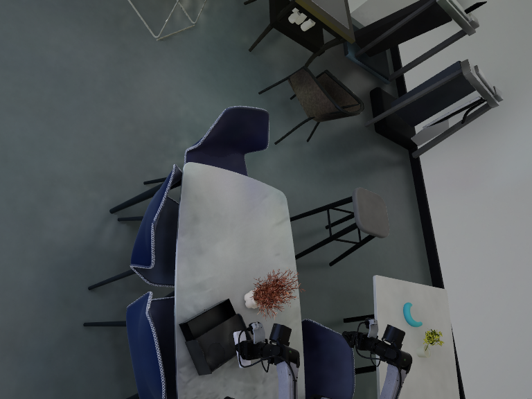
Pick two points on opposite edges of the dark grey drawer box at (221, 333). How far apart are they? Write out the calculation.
Real size ≈ 25.9 cm
Opposite edges: (187, 348), (245, 324)
Apparent size = √((245 - 187)² + (348 - 324)²) = 63 px
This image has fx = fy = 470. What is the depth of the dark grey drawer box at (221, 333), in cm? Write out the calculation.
Distance from the camera = focal length × real size / apparent size = 470 × 25.9 / 63 = 193.2 cm
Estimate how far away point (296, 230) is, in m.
3.523
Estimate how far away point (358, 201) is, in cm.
303.9
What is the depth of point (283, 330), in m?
1.658
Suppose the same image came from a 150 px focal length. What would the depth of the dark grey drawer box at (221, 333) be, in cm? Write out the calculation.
Distance from the camera = focal length × real size / apparent size = 150 × 25.9 / 63 = 61.7 cm
